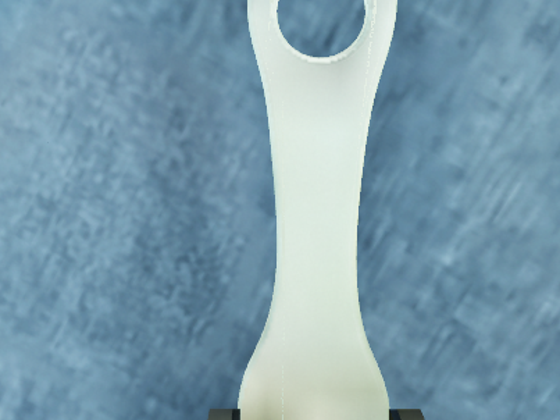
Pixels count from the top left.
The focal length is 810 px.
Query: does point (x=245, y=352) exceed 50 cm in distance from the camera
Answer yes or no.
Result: No.
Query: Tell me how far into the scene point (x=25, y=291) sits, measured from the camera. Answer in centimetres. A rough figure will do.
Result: 23 cm, roughly.
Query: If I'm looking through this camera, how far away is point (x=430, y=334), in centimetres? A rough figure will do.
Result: Approximately 23 cm.
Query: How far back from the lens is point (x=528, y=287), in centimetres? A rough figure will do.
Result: The camera is 23 cm from point (x=528, y=287).
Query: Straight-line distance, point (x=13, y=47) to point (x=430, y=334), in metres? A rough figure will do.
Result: Just about 0.14 m.
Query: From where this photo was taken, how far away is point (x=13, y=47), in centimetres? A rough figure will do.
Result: 21 cm.
